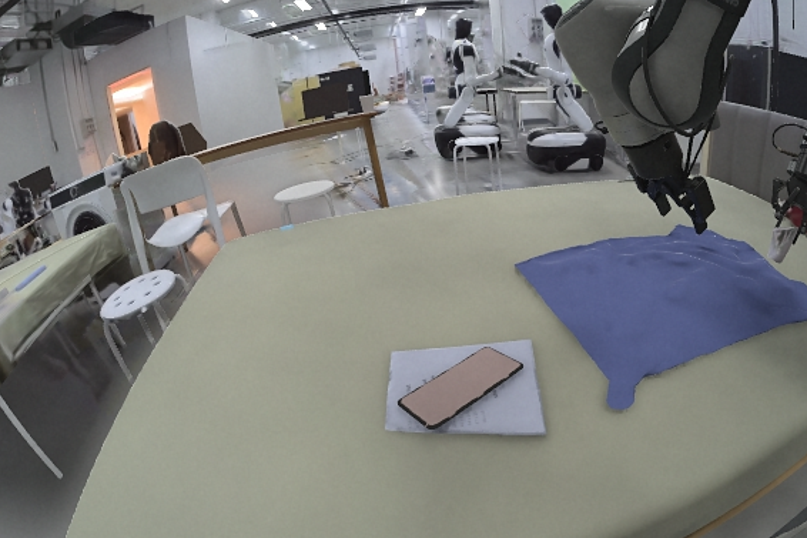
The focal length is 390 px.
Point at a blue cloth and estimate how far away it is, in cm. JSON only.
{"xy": [622, 328], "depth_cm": 59.7}
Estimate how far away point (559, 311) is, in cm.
66.5
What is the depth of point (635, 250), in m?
0.850
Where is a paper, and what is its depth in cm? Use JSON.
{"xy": [512, 417], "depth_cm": 47.0}
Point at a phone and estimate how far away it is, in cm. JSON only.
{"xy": [458, 378], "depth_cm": 53.3}
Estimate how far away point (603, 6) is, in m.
0.309
